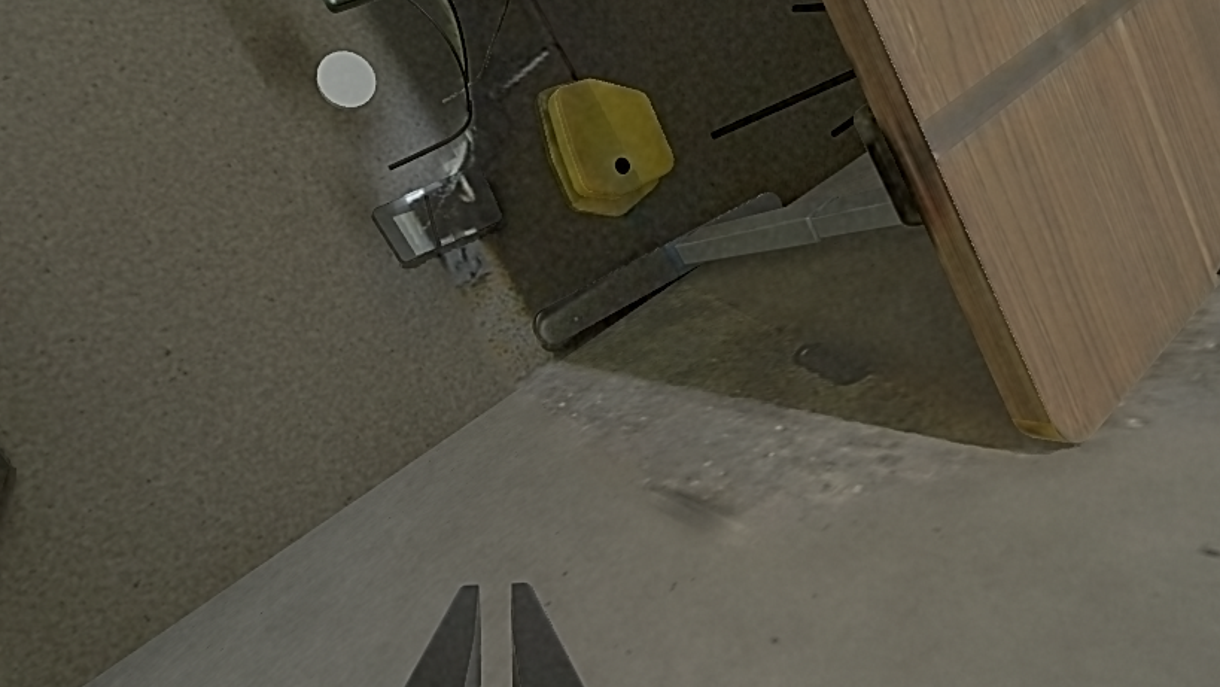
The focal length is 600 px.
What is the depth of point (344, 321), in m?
1.061
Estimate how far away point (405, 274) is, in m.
1.102
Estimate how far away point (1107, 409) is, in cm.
39.5
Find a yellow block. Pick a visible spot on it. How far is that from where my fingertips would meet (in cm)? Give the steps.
Where the fingertips would meet: at (495, 613), depth ≈ 10.2 cm
Yellow block: at (583, 121), depth ≈ 116.1 cm
Ahead = object depth − fingertip depth = 116.1 − 10.2 = 105.9 cm
Right of the fingertips ≈ 11.3 cm
Down from the fingertips ≈ -39.2 cm
Straight-line distance = √(ahead² + right² + down²) = √(105.9² + 11.3² + (-39.2)²) = 113.5 cm
